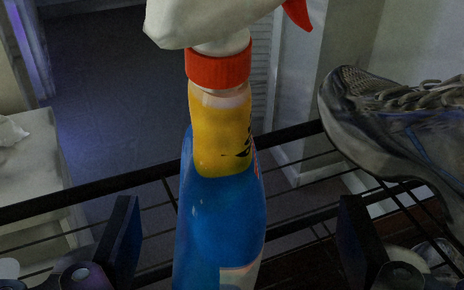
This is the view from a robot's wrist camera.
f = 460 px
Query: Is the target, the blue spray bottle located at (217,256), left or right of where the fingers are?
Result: left
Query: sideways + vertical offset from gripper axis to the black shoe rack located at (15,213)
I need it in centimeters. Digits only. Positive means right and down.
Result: [-19.2, 13.7]
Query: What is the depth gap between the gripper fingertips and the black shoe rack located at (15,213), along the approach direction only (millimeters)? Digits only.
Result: 178
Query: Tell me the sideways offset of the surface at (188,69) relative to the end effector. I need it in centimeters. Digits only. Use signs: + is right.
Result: -2.4
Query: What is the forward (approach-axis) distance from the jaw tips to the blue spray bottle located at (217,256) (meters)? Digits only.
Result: 0.054
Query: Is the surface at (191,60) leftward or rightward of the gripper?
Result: left
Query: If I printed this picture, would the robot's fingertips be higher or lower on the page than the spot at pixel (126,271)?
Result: higher
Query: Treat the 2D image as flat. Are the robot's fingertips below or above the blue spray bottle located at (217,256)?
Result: above
